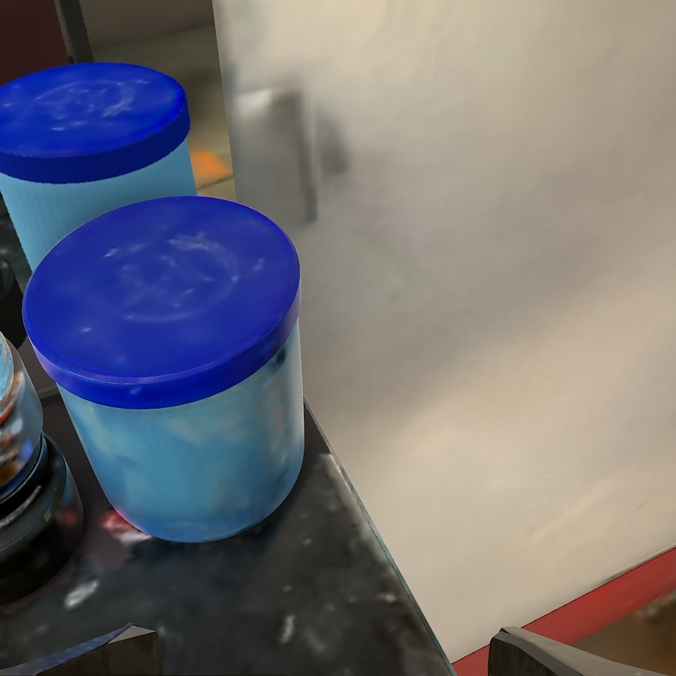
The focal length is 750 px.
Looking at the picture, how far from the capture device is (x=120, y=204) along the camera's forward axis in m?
0.367

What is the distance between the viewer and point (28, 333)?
0.285 metres

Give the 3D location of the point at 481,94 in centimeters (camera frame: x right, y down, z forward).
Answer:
(8.3, -14.2, 43.5)

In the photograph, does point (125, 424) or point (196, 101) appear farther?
point (196, 101)

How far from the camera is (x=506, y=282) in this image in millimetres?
570

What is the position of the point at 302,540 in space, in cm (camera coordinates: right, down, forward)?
(-1.8, 10.0, 37.0)

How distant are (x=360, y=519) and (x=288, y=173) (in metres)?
0.189

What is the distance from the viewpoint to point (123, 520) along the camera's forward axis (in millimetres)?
376

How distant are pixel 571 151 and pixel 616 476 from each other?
0.549 metres

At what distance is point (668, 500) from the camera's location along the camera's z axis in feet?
3.529

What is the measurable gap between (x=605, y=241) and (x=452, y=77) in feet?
0.780

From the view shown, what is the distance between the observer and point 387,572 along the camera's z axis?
0.358m

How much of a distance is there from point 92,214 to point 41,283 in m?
0.073

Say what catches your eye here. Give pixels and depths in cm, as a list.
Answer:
- black jar (33,537): 32.6 cm

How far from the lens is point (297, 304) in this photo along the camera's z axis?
0.307 metres

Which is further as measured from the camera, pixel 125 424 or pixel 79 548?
pixel 79 548

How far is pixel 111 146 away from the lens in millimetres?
346
